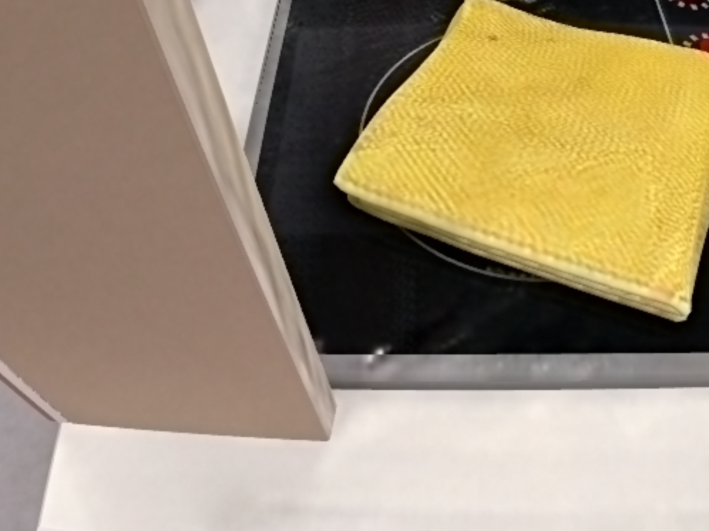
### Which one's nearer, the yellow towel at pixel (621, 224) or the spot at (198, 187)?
spot at (198, 187)

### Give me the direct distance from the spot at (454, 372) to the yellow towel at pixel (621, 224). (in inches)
2.3

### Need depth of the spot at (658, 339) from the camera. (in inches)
7.1

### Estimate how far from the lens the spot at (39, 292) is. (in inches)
5.1

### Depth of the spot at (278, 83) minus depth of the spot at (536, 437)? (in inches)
2.9

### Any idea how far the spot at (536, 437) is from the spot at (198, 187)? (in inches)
4.5

